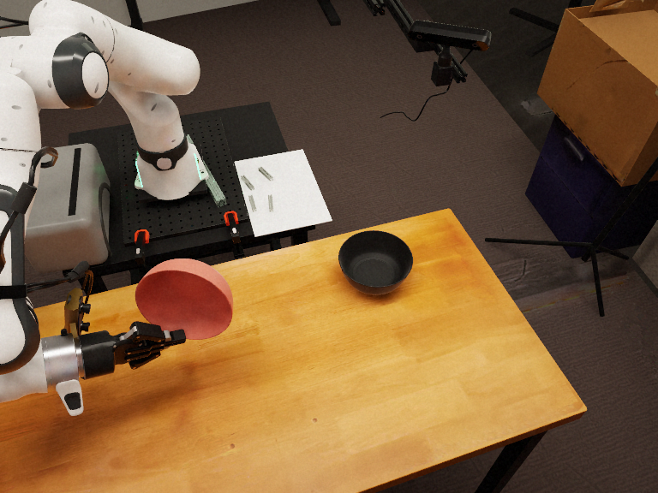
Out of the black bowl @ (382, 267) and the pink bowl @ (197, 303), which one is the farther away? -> the black bowl
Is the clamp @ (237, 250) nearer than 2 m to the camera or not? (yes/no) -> yes
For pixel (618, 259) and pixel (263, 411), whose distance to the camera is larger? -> pixel (618, 259)
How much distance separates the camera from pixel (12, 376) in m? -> around 0.81 m
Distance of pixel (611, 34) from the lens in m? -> around 1.94 m
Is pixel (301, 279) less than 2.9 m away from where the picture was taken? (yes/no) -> yes
